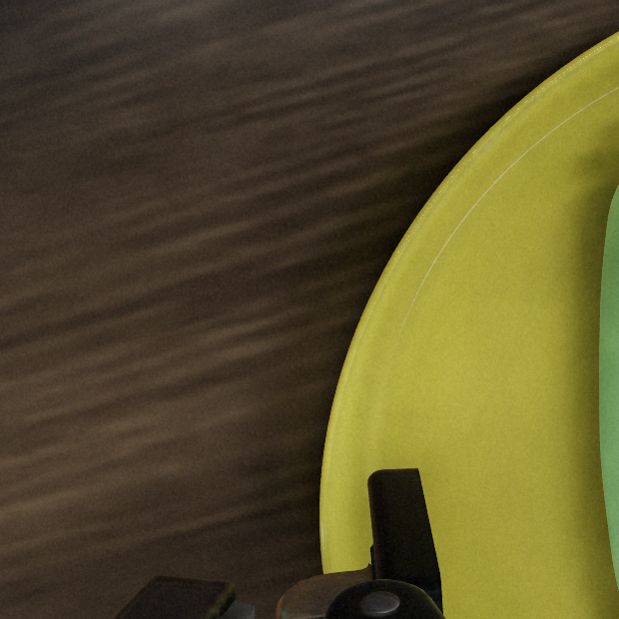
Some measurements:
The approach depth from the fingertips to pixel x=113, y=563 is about 4.5 centimeters.
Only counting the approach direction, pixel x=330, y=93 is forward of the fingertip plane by 5.0 centimeters.
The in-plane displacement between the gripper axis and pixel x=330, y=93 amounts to 2.6 centimeters left and 5.8 centimeters up.
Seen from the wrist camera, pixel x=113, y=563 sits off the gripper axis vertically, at 3.0 centimeters down.
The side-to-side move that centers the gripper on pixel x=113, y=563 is 6.7 centimeters left.
